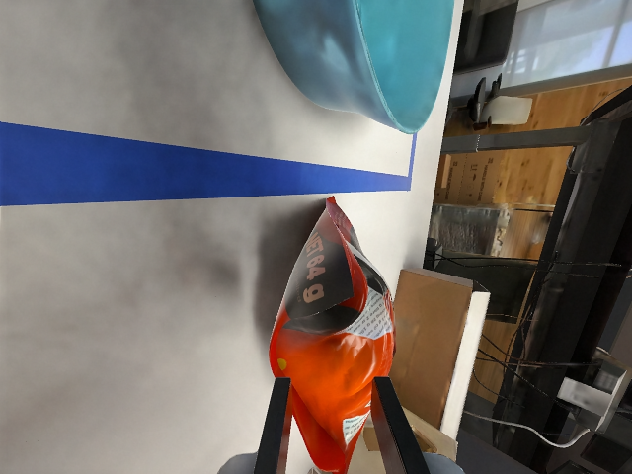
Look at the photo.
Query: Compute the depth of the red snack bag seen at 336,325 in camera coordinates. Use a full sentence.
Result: Seen from the camera, the red snack bag seen at 336,325 lies at a depth of 0.090 m.
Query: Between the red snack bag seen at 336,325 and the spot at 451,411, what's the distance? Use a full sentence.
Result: Between the red snack bag seen at 336,325 and the spot at 451,411, the distance is 0.436 m.
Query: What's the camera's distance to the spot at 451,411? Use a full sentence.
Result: The camera sees the spot at 451,411 at a depth of 0.360 m.
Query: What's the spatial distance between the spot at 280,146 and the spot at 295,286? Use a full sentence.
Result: The segment joining the spot at 280,146 and the spot at 295,286 has a length of 0.092 m.
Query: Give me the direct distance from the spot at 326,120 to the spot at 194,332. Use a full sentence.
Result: The segment joining the spot at 326,120 and the spot at 194,332 has a length of 0.174 m.
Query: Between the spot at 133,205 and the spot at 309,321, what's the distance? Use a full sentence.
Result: The spot at 133,205 and the spot at 309,321 are 0.090 m apart.
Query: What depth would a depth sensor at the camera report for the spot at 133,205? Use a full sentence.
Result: Along the camera's viewing axis, the spot at 133,205 is 0.086 m out.
